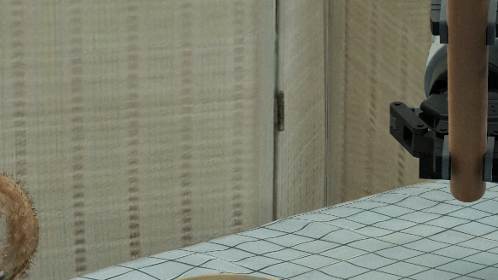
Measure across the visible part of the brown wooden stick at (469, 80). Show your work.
Real span ~ 2.7 cm
Opposite edges: (447, 80), (487, 80)
Span in the image = 487 - 447 = 40 px
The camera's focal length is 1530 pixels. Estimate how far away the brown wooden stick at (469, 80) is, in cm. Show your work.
Distance from the camera = focal length * real span / span in the image = 1530 * 2.7 / 40 = 103.3 cm
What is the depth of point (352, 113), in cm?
224.2
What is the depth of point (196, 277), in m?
1.27
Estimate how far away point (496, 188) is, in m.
1.86
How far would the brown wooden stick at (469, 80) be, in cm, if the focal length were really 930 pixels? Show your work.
Distance from the camera = focal length * real span / span in the image = 930 * 2.7 / 40 = 62.8 cm
